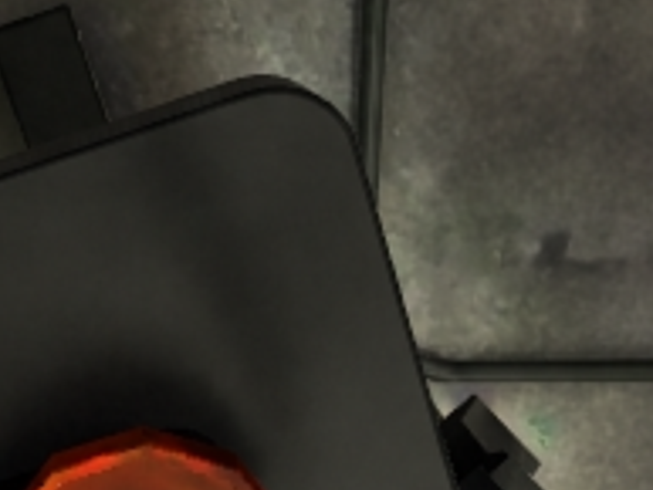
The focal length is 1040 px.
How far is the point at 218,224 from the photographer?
219mm

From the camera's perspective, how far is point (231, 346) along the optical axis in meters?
0.23

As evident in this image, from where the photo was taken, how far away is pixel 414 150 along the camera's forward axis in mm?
1003

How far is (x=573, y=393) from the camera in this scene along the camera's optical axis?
1.10m

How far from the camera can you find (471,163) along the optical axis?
1.02 m

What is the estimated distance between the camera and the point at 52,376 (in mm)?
220

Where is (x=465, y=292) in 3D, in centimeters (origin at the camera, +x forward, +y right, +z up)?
(105.2, 12.5, -4.4)

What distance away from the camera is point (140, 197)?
0.701 feet

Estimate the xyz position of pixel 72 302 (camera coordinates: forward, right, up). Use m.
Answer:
(0.217, -0.054, -0.012)

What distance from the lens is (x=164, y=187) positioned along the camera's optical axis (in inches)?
8.43

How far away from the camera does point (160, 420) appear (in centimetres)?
22.8
